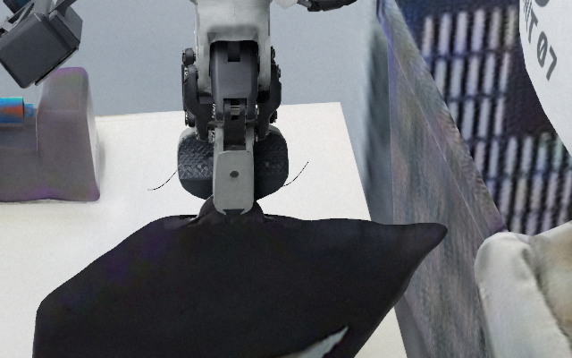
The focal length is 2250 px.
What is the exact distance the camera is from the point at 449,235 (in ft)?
7.604

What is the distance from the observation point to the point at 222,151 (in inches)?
45.86

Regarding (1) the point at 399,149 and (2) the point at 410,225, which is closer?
(2) the point at 410,225

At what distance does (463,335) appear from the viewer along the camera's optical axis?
7.675 ft

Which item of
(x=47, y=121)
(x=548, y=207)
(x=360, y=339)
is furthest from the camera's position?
(x=548, y=207)

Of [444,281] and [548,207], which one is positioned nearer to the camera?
[444,281]

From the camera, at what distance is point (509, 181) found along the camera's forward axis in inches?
102.27

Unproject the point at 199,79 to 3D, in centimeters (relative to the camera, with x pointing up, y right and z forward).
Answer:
(5.1, -4.4, 115.5)

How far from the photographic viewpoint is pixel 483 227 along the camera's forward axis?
6.988ft

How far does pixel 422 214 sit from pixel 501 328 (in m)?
0.433

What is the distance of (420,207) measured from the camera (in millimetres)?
2426

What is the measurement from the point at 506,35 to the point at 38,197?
97.5cm

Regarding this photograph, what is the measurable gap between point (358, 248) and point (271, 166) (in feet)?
0.238

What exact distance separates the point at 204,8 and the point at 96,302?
201 mm

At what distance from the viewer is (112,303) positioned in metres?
1.253

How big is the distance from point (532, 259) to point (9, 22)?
101.0 cm

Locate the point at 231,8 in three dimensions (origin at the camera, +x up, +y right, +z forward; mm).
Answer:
(86, -28, 1138)

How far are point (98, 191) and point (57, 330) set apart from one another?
0.365 metres

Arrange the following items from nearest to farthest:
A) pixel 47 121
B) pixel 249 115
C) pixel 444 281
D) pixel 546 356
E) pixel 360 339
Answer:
1. pixel 249 115
2. pixel 360 339
3. pixel 47 121
4. pixel 546 356
5. pixel 444 281

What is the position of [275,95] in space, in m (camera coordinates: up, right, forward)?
(0.043, -0.005, 1.162)

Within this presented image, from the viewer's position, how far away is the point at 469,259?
7.376 feet

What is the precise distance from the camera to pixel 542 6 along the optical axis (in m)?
0.911

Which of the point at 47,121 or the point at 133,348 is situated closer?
the point at 133,348
